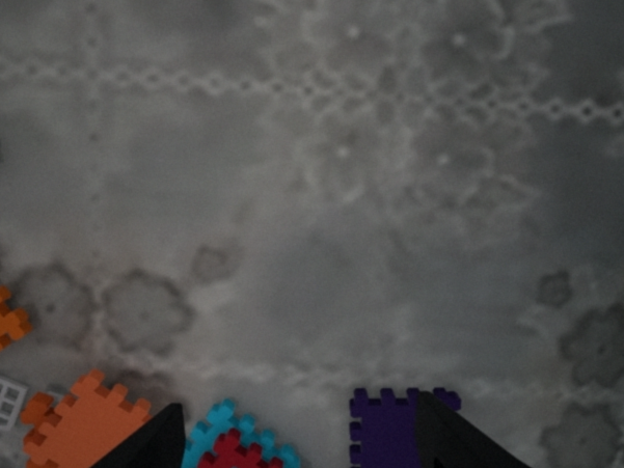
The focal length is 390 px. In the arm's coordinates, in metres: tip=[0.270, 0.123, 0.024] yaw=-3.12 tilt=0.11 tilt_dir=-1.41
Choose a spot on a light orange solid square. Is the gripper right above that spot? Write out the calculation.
Light orange solid square: at (84, 445)
Spot straight below the gripper: (303, 315)
Error right in the picture: about -0.089 m
Error up in the picture: about -0.050 m
Picture right, in the arm's axes = (cos(yaw), sin(yaw)) = (cos(-3.12), sin(-3.12)) = (-1.000, -0.022)
Picture up, in the arm's axes = (-sin(yaw), cos(yaw)) = (0.022, -1.000)
Move = error right * picture right + error up * picture up = -0.089 * (-1.000, -0.022) + (-0.050) * (0.022, -1.000) = (0.088, 0.052) m
Target = tip + move = (0.270, 0.123) + (0.088, 0.052) = (0.358, 0.175) m
Distance to move = sqrt(0.088^2 + 0.052^2) = 0.102 m
Lined up (within 0.02 m)? 0.102 >= 0.02, so no
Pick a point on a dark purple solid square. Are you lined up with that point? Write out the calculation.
Dark purple solid square: at (380, 455)
Spot straight below the gripper: (303, 315)
Error right in the picture: about 0.033 m
Error up in the picture: about -0.062 m
Picture right, in the arm's axes = (cos(yaw), sin(yaw)) = (cos(-3.12), sin(-3.12)) = (-1.000, -0.022)
Picture up, in the arm's axes = (-sin(yaw), cos(yaw)) = (0.022, -1.000)
Move = error right * picture right + error up * picture up = 0.033 * (-1.000, -0.022) + (-0.062) * (0.022, -1.000) = (-0.034, 0.061) m
Target = tip + move = (0.270, 0.123) + (-0.034, 0.061) = (0.236, 0.184) m
Distance to move = sqrt((-0.034)^2 + 0.061^2) = 0.070 m
Lined up (within 0.02 m)? 0.070 >= 0.02, so no
